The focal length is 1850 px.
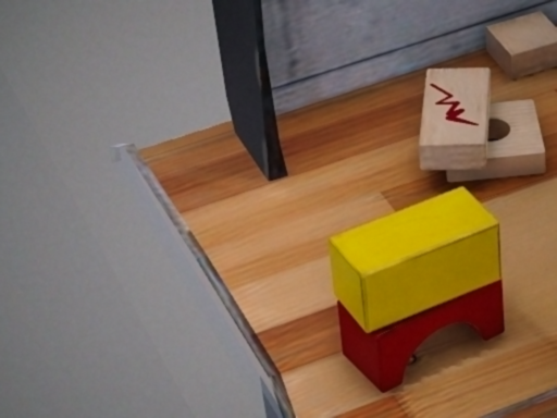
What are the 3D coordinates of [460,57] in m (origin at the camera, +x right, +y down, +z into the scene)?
(0.089, -0.074, 0.906)

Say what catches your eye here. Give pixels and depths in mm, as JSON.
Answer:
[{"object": "yellow bar", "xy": [409, 259], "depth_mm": 694}, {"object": "small light wooden block", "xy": [532, 46], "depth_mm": 880}, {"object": "red block", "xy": [380, 354], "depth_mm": 709}]

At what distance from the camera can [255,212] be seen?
82.4 cm

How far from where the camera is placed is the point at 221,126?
880 millimetres

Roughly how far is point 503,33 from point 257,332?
8.74 inches

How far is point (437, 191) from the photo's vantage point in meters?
0.823

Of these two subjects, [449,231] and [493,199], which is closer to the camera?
[449,231]

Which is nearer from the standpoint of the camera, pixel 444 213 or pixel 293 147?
pixel 444 213

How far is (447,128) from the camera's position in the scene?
81.4cm

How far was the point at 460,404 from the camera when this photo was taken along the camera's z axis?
0.714 m

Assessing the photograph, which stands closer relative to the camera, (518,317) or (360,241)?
(360,241)

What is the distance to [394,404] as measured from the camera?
0.718 meters

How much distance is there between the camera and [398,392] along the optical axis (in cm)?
72.3

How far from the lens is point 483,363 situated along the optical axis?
2.399ft

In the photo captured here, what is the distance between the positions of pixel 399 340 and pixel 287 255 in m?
0.101

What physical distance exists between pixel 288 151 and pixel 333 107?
0.040 m

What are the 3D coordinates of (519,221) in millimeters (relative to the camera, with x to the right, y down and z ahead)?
(104, 5, 799)

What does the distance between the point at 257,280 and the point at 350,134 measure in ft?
0.360
